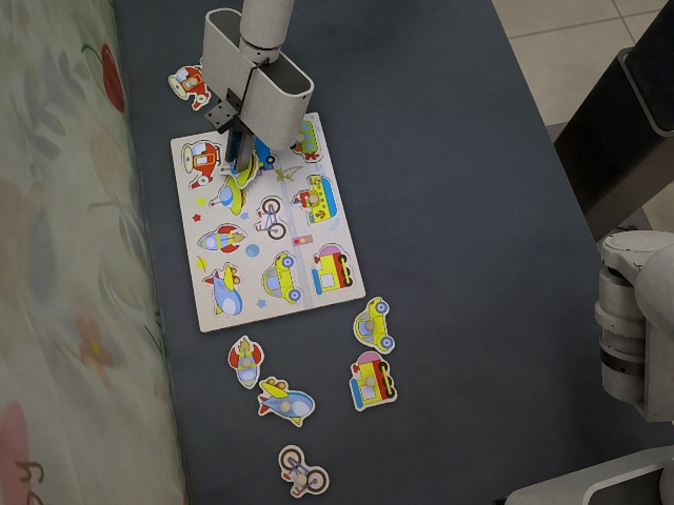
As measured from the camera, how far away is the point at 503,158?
0.86 metres

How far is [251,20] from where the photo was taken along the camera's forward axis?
61.3 centimetres

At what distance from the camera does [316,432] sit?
2.350 feet

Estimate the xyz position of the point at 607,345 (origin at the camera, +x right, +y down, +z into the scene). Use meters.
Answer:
(0.237, 0.082, 0.506)

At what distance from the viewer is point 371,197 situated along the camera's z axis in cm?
83.1

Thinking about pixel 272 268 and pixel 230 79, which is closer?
pixel 230 79

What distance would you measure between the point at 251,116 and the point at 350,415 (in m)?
0.39

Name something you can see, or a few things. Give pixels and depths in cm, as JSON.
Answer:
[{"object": "pale wooden vehicle puzzle board", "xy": [245, 281], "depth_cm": 77.3}]

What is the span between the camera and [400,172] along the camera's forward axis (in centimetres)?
84.7

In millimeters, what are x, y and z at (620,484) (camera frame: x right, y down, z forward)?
(169, 139, 345)

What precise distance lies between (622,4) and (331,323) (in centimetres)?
177.0

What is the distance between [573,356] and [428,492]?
0.26 metres

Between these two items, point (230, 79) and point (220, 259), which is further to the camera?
point (220, 259)

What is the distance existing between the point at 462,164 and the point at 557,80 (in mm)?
1162

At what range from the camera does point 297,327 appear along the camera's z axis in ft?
2.50

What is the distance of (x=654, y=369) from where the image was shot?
0.46 metres

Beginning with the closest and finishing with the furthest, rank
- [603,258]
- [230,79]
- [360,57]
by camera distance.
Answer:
[603,258]
[230,79]
[360,57]

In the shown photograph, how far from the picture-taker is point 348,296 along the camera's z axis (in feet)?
2.53
